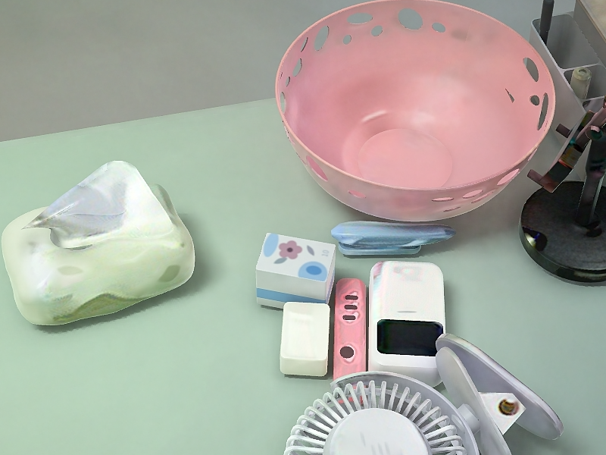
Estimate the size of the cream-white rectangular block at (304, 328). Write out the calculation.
Actual span ≈ 6.5 cm
Edge pixels: (302, 375), (306, 302)
Span in the image = sqrt((306 - 302)^2 + (375 - 302)^2) = 73 px
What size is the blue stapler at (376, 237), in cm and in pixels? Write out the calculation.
Actual span ≈ 10.8 cm
Edge pixels: (333, 237), (449, 237)
Span in the image = 449 - 333 = 116 px
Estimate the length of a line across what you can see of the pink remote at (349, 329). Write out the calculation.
Actual span ≈ 2.8 cm
Edge pixels: (334, 329), (365, 329)
Span in the image = 365 - 334 = 31 px
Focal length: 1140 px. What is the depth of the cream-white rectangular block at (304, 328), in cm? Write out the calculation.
Distance from the camera = focal length * actual span / span in the image = 1140 * 6.5 / 73 = 101.5 cm
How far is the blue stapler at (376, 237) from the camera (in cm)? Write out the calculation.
Distance from the camera = focal length * actual span / span in the image = 1140 * 10.8 / 116 = 106.1 cm
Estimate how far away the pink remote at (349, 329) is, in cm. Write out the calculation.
Distance from the camera = focal length * actual span / span in the image = 1140 * 2.8 / 31 = 103.0 cm
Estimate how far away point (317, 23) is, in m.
1.133
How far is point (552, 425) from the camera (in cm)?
88.4
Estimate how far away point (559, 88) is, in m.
1.133
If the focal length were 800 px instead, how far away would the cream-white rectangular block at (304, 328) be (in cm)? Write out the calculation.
Distance from the camera = focal length * actual span / span in the image = 800 * 6.5 / 73 = 71.2 cm
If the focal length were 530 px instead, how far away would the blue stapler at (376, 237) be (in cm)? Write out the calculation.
Distance from the camera = focal length * actual span / span in the image = 530 * 10.8 / 116 = 49.3 cm
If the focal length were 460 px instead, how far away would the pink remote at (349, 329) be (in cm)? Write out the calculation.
Distance from the camera = focal length * actual span / span in the image = 460 * 2.8 / 31 = 41.5 cm
